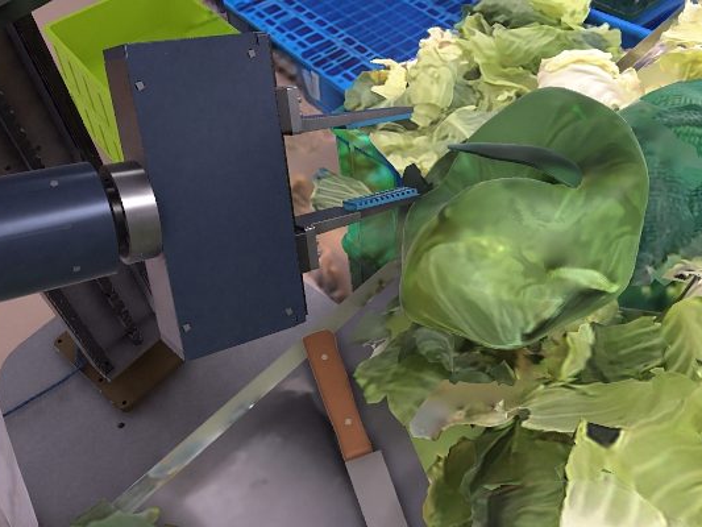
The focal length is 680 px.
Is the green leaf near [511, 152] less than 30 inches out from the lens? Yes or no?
Yes
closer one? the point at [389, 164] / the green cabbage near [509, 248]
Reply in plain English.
I'd say the green cabbage near [509, 248].
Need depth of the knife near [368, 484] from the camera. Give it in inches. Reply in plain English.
The depth is 18.5 inches.
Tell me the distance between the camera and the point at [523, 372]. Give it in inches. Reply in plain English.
It's about 19.0 inches away.
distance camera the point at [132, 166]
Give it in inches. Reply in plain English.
About 13.0 inches from the camera.
